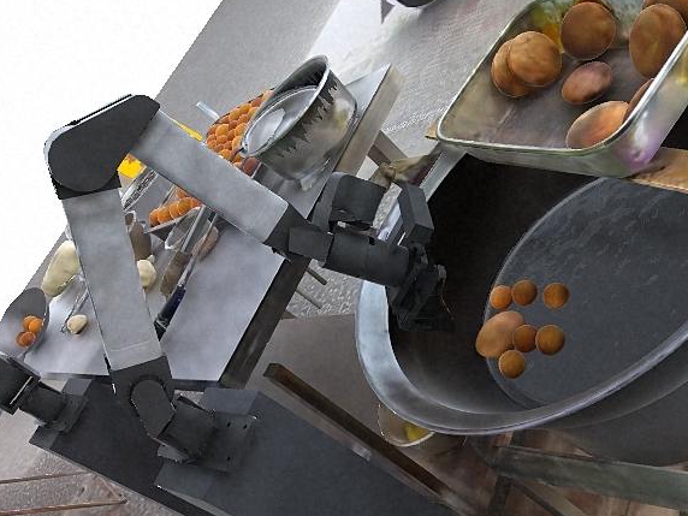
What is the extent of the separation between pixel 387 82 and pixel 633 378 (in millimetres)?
725

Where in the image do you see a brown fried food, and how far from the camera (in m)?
(529, 61), 0.973 m

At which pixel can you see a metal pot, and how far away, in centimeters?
(284, 158), 114.1 centimeters

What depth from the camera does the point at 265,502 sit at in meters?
0.864

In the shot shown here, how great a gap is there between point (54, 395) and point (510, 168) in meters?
0.916

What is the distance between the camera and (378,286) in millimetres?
1069

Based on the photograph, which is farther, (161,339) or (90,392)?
(90,392)

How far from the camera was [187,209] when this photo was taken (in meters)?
1.425

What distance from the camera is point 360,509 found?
94.4 cm

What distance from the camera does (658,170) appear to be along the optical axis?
0.748m

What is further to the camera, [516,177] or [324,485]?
[516,177]

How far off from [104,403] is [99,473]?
12.7 cm

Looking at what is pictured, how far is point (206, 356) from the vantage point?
104.4 cm

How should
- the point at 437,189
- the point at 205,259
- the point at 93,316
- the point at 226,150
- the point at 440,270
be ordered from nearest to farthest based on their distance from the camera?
the point at 440,270 < the point at 437,189 < the point at 205,259 < the point at 226,150 < the point at 93,316

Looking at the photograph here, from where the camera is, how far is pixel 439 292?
90.5 centimetres

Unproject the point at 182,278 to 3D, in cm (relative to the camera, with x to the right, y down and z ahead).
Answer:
(-29.1, 3.7, 133.1)

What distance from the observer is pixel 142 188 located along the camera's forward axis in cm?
172.7

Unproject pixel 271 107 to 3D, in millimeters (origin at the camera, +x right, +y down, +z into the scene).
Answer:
(-122, -253, 1250)

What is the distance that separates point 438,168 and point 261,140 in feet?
0.905
